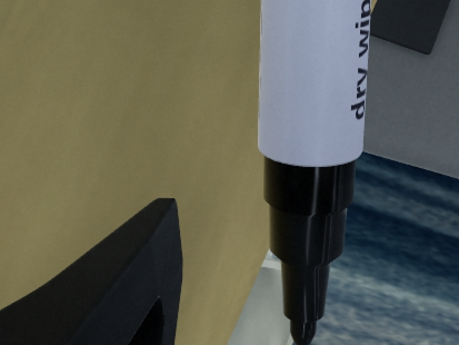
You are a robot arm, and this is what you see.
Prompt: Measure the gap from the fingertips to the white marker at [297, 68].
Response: 2.5 cm.

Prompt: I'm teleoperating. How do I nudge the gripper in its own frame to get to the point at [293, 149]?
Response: Left 0.4 cm / up 1.1 cm / forward 0.6 cm.

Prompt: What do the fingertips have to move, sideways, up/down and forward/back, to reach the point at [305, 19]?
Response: Left 0.3 cm / up 3.0 cm / forward 1.1 cm.

